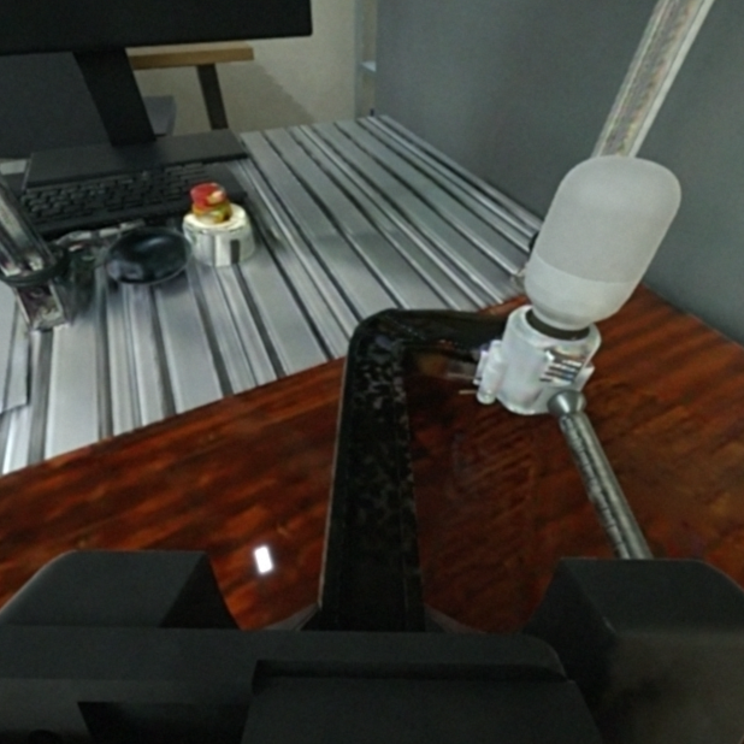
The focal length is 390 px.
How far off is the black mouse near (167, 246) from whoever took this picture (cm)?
33.9 cm.

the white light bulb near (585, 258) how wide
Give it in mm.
47 mm.

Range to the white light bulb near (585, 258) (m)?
0.161 m.

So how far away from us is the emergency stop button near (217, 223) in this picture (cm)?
36.0 cm.

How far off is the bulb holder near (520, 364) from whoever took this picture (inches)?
8.2 in.

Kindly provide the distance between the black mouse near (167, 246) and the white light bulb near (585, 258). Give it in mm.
322 mm.

